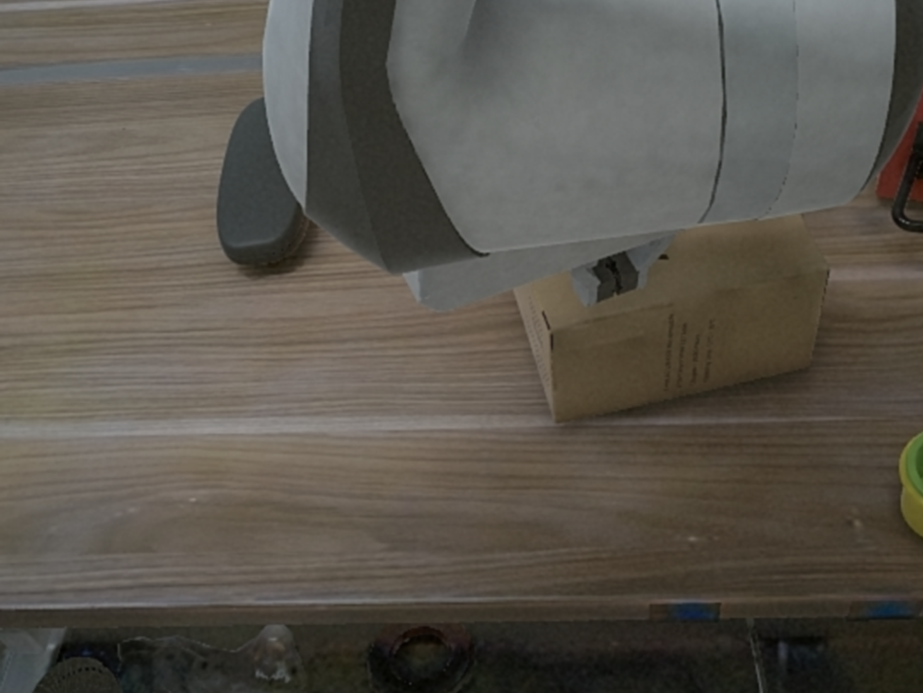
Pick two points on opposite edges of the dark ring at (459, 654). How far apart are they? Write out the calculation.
Actual size: about 13.6 cm
Edge pixels: (367, 666), (472, 664)
Apparent size = sqrt((472 - 367)^2 + (666 - 664)^2) = 105 px
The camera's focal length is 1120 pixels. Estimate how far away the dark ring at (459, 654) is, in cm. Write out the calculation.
Depth = focal length * actual size / apparent size = 1120 * 13.6 / 105 = 145.1 cm
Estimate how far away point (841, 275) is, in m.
0.70
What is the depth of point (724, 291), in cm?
58.2
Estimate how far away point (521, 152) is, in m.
0.27
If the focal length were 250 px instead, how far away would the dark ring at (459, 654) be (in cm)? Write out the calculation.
Depth = focal length * actual size / apparent size = 250 * 13.6 / 105 = 32.4 cm
